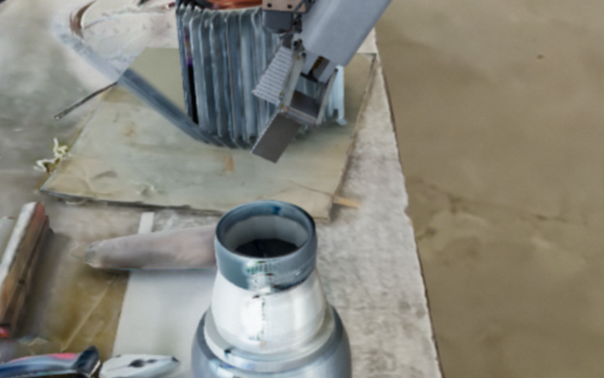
Using depth, how far is the spot at <353, 145> from the pliers seen at <144, 372>?
a: 39 centimeters
b: 59 centimeters
Answer: a: 39 centimeters
What distance is the pliers seen at <144, 372> from the camera at?
a: 112 centimeters
b: 70 centimeters
Answer: a: 112 centimeters
Camera distance of the spot at <60, 281>?
a: 80 centimeters
b: 52 centimeters
c: 125 centimeters
d: 33 centimeters
Answer: c: 125 centimeters
Tell me the distance between the camera and the spot at <353, 145>.
a: 141 centimeters
b: 292 centimeters
Answer: a: 141 centimeters
distance from the spot at <60, 281> to the spot at <268, 364>?
a: 12 centimeters
b: 24 centimeters
c: 50 centimeters
Answer: c: 50 centimeters
Along the viewing direction, how far away is the spot at <80, 276>?
a: 32 centimeters
b: 63 centimeters
c: 125 centimeters
d: 16 centimeters
Answer: c: 125 centimeters
Depth of the spot at <375, 372> from the viewer?
a: 113 centimeters
b: 59 centimeters
Answer: a: 113 centimeters
Can you measure the spot at <375, 372> to the spot at <80, 276>?
a: 29 centimeters
b: 64 centimeters
Answer: a: 29 centimeters
